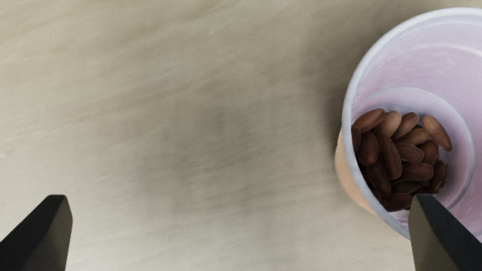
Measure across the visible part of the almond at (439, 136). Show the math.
Real span ≈ 2.4 cm
Edge pixels: (424, 115), (451, 151)
Span in pixels = √((451 − 424)² + (151 − 115)²) = 45 px
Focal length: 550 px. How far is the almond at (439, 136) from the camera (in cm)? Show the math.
Distance from the camera = focal length × real span ÷ span in pixels = 550 × 2.4 ÷ 45 = 29.3 cm
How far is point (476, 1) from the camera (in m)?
0.344
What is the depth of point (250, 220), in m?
0.323
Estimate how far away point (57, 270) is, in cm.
13.0
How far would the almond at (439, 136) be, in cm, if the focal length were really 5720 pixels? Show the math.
Distance from the camera = focal length × real span ÷ span in pixels = 5720 × 2.4 ÷ 45 = 305.1 cm
